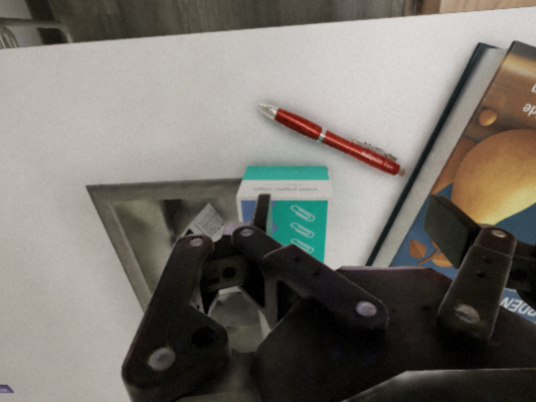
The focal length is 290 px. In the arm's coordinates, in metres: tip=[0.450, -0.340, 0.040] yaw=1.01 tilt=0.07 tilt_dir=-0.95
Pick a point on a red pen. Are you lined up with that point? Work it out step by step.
Red pen: pixel (316, 131)
Spot straight below the gripper: (331, 148)
Error right in the picture ≈ -0.015 m
Error up in the picture ≈ 0.018 m
Picture right, in the arm's axes = (cos(yaw), sin(yaw)) = (cos(1.01), sin(1.01)) = (0.532, 0.847)
Picture up, in the arm's axes = (-sin(yaw), cos(yaw)) = (-0.847, 0.532)
Move = error right × picture right + error up × picture up = -0.015 × (0.532, 0.847) + 0.018 × (-0.847, 0.532) = (-0.023, -0.003) m
Goal = tip + move = (0.450, -0.340) + (-0.023, -0.003) = (0.427, -0.343) m
Distance to move = √((-0.023)² + (-0.003)²) = 0.023 m
Lined up (within 0.02 m)? 0.023 ≥ 0.02, so no
